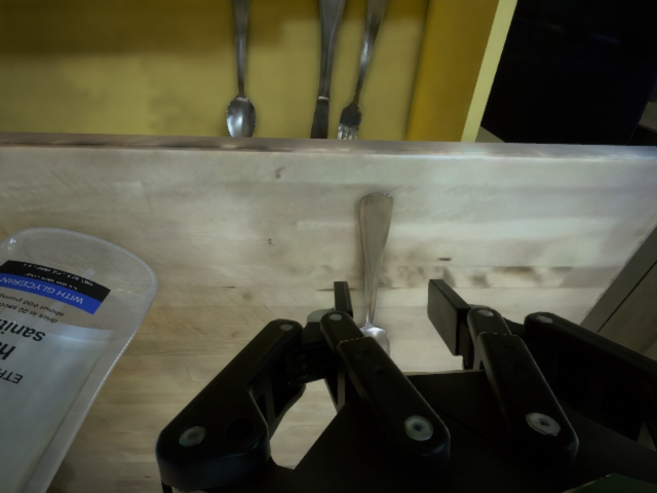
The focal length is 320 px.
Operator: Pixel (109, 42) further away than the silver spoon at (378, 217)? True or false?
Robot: true
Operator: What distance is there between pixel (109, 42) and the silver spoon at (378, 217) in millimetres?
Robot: about 361 millimeters
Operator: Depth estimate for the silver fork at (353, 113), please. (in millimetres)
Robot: about 390 millimeters
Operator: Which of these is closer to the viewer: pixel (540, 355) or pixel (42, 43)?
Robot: pixel (540, 355)
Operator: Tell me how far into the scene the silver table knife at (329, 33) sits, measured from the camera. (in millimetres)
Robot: about 337 millimeters
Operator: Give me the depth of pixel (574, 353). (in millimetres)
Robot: about 107 millimeters
